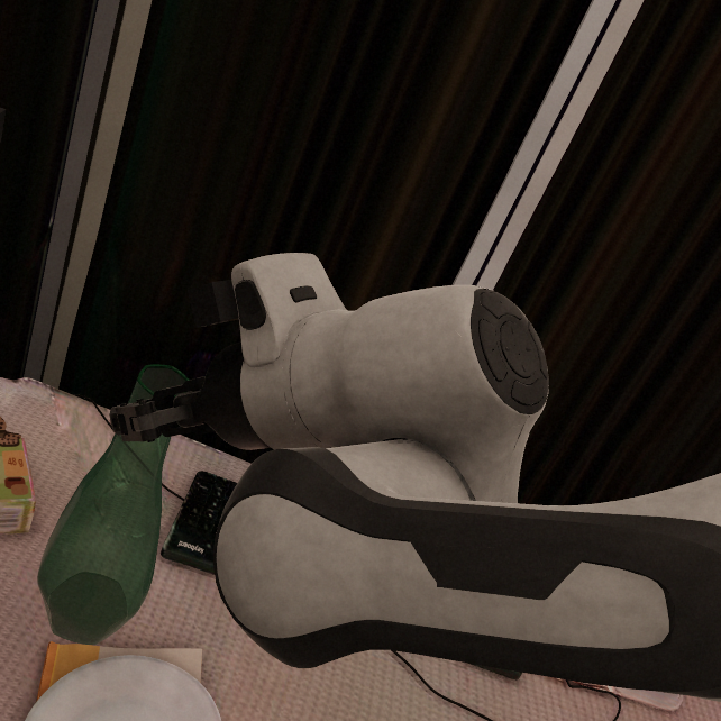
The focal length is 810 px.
Is the separation between the spot at (176, 528) and the camera under 70 centimetres? Write 1 for yes and 0 for no. 0
Is the separation between the green translucent container at (85, 602) and the camera under 35 centimetres? Write 1 for yes and 0 for no. 0
Is the separation between the spot at (463, 455) and the camera under 30 centimetres? Write 1 for yes and 0 for no. 0
